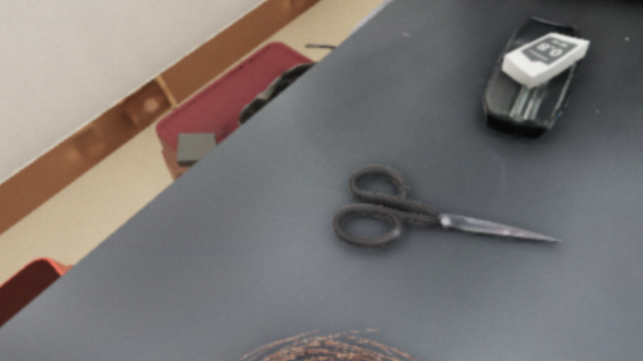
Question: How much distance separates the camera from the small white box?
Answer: 14 in.

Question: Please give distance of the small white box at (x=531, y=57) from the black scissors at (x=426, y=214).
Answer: 6 in.

